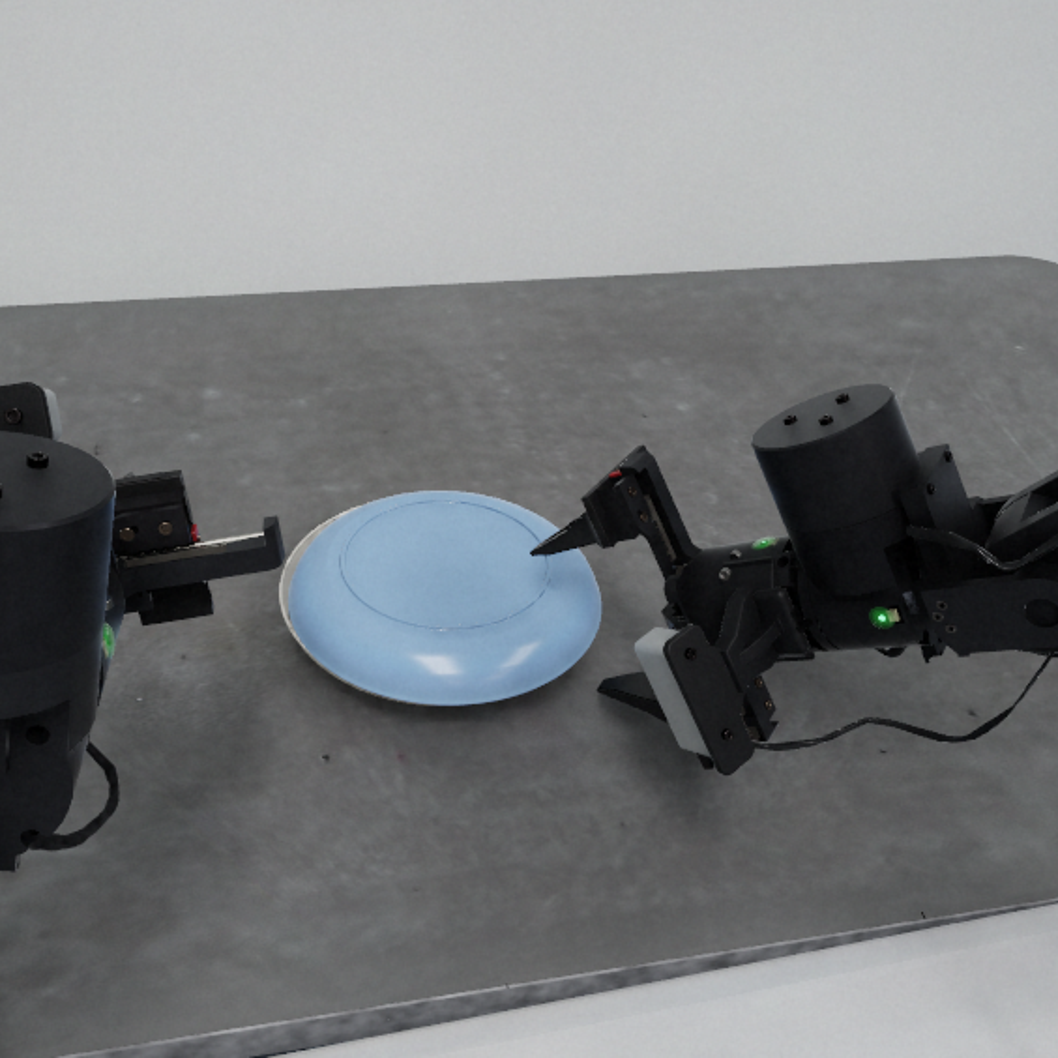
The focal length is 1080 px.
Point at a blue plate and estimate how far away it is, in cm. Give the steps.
Location: (474, 630)
Edge pixels: (288, 598), (600, 598)
Size in pixels = 600 - 288 = 312 px
Physical size ~ 18.9 cm
Distance = focal length * physical size / size in pixels = 1080 * 18.9 / 312 = 65.4 cm
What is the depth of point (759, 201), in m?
1.137
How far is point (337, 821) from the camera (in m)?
0.572
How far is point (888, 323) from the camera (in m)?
1.078
